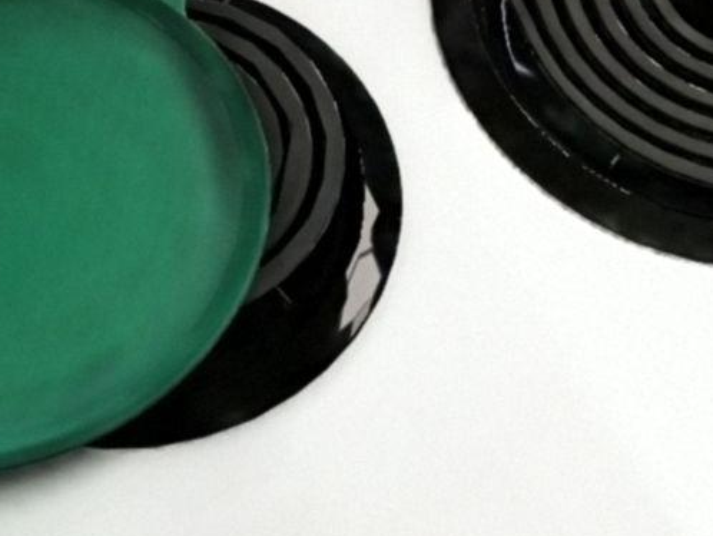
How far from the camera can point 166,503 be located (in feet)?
0.879

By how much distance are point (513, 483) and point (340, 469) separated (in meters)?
0.059

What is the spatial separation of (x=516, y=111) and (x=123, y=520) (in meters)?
0.208

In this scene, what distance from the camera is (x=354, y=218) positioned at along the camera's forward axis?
0.320 meters

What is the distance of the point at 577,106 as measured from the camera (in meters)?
0.333

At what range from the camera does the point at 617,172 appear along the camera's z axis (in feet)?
1.184

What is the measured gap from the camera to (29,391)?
0.868 ft

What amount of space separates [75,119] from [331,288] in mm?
107

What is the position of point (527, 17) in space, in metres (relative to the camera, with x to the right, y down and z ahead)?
(0.070, -0.101, 0.349)

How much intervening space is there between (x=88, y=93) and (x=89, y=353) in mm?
98

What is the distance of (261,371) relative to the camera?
0.928 feet

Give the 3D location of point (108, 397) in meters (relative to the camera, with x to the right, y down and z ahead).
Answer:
(-0.078, 0.041, 0.265)

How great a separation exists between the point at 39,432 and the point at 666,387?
21.3 cm

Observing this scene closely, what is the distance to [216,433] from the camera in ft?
0.916

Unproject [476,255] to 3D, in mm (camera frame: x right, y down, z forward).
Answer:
(45, -4, 316)

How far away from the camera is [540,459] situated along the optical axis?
0.286 meters

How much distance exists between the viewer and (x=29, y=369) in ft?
0.878
